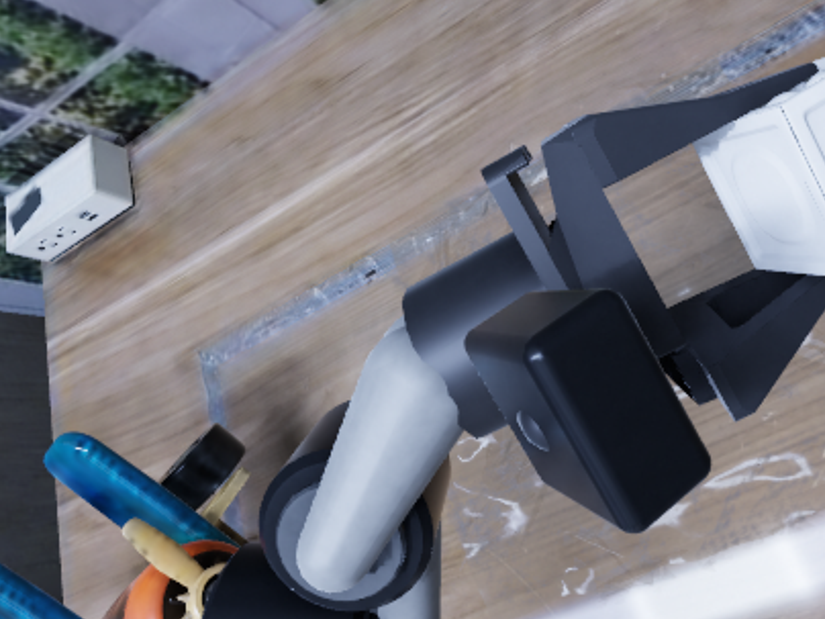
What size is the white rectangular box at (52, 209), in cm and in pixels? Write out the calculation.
True size ≈ 15.2 cm
Edge pixels: (6, 241), (128, 159)
Size in pixels = √((128 − 6)² + (241 − 159)²) = 147 px
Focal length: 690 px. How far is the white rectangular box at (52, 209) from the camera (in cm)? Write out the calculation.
Distance from the camera = focal length × true size / size in pixels = 690 × 15.2 / 147 = 71.3 cm
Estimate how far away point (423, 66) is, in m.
0.581
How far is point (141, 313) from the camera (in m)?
0.669
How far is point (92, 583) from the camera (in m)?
0.619
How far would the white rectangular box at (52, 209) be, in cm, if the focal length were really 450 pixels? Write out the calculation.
Distance from the camera = focal length × true size / size in pixels = 450 × 15.2 / 147 = 46.5 cm
